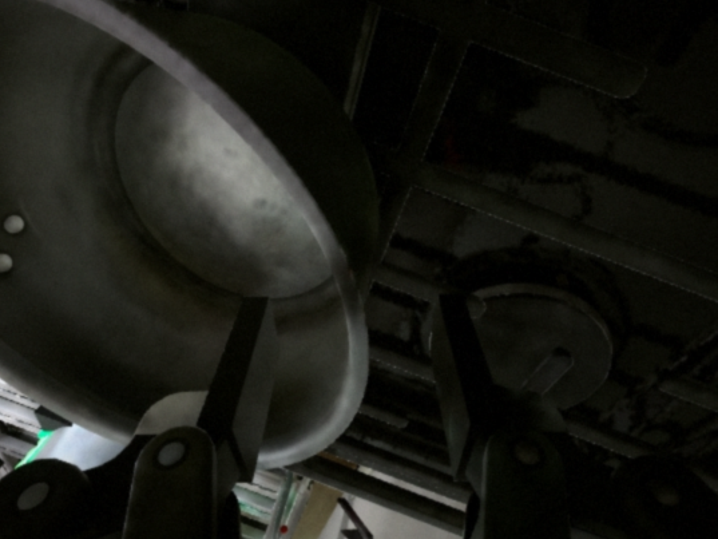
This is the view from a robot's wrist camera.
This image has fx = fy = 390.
> What's the distance to the stove grate at pixel (579, 62) from the camera position?
Options: 5 cm | 12 cm | 3 cm | 7 cm
12 cm
> I'm checking: the spot at (273, 26) further than 30 cm from the camera?
Options: Yes | No
No
> What's the range from the camera to the spot at (119, 504)?
Options: 6 cm | 3 cm
6 cm
> Is the spot at (365, 520) more in the foreground than the spot at (574, 262)?
Options: Yes | No
No
> The spot at (221, 154) — depth?
Options: 16 cm | 24 cm | 35 cm
16 cm
> Is the camera closer to the spot at (217, 0) than to the spot at (11, 56)?
Options: No | Yes
No
> How far do you reckon the stove grate at pixel (579, 62) is from the spot at (365, 520)?
Options: 113 cm | 300 cm | 184 cm | 488 cm
184 cm
